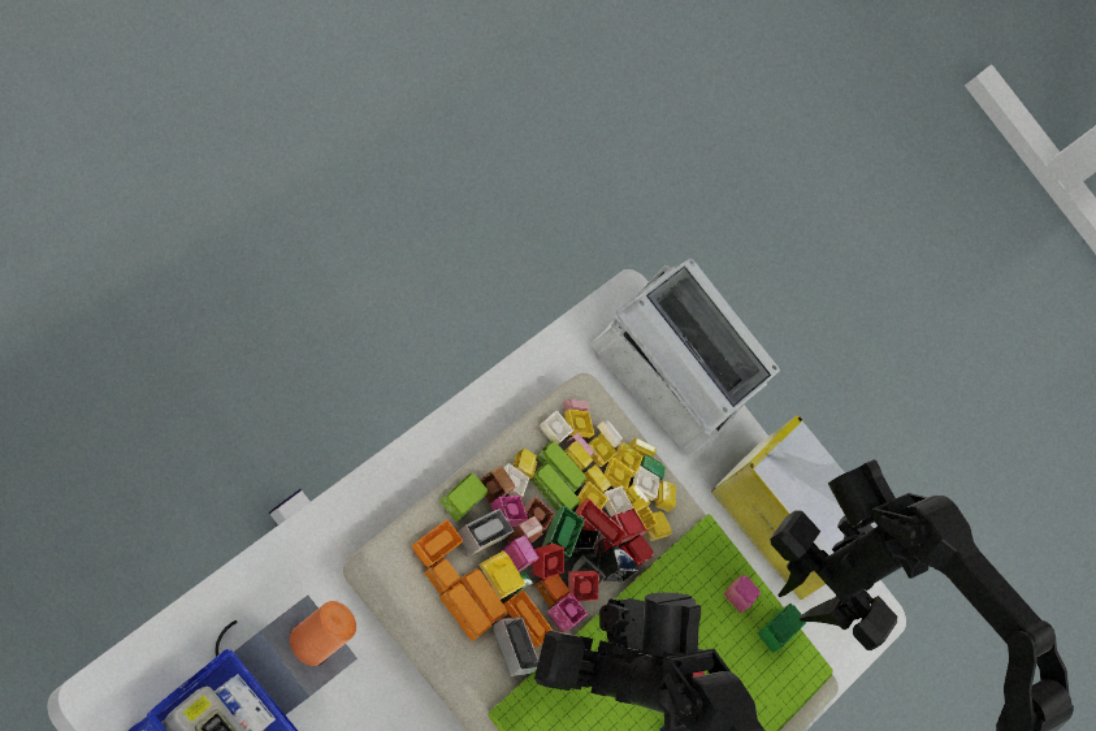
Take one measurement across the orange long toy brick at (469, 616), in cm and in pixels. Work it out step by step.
True size ≈ 6.3 cm
Opposite edges: (449, 589), (482, 633)
Apparent size = √((482 - 449)² + (633 - 589)²) = 55 px
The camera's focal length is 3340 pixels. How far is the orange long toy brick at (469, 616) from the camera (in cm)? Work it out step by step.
Distance from the camera = focal length · true size / apparent size = 3340 · 6.3 / 55 = 382.6 cm
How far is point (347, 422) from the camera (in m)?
5.01
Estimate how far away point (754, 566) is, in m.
4.27
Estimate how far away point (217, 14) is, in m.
5.25
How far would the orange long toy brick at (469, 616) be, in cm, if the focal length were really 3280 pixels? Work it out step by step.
Distance from the camera = focal length · true size / apparent size = 3280 · 6.3 / 55 = 375.7 cm
